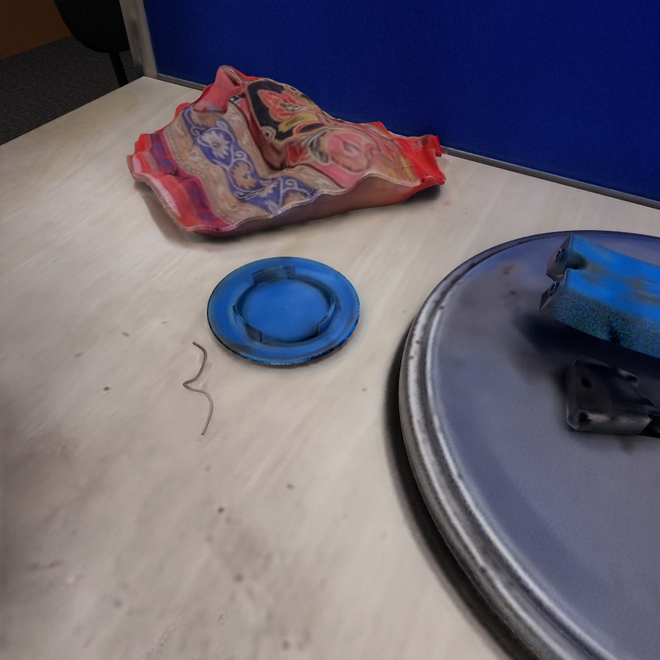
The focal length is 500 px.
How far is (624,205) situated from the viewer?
0.880 feet

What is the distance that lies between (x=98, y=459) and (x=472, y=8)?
0.265 metres

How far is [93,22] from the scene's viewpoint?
83.2 centimetres

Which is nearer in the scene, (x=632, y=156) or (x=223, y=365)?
(x=223, y=365)

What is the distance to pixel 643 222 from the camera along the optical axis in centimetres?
25.8

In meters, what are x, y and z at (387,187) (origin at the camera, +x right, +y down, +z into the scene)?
(0.029, -0.070, 0.247)

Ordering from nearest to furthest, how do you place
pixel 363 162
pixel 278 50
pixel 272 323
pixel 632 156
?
pixel 272 323 < pixel 363 162 < pixel 632 156 < pixel 278 50

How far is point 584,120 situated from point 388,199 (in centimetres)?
11.1

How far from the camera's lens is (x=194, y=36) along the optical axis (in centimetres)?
33.3

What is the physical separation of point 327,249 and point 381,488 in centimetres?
12.0

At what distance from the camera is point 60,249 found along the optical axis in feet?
0.751

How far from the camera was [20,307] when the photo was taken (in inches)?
7.99

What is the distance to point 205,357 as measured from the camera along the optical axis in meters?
0.187

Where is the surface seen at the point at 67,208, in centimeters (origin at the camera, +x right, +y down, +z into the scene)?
(-13.2, -6.1, 25.1)

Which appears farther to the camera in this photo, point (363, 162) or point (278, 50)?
point (278, 50)

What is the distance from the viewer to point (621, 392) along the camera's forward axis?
144 mm

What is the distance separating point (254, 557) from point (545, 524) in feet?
0.259
